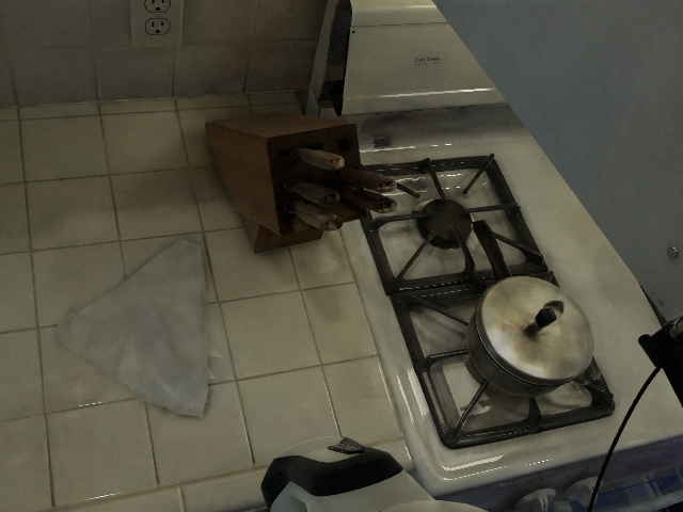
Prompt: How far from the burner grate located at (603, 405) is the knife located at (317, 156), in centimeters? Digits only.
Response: 54.1

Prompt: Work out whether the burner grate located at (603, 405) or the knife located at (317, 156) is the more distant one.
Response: burner grate

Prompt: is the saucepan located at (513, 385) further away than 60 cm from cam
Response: Yes.

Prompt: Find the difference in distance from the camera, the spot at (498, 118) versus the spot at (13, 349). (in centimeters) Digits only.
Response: 35.4

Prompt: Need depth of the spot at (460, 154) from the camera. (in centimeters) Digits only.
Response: 123.5

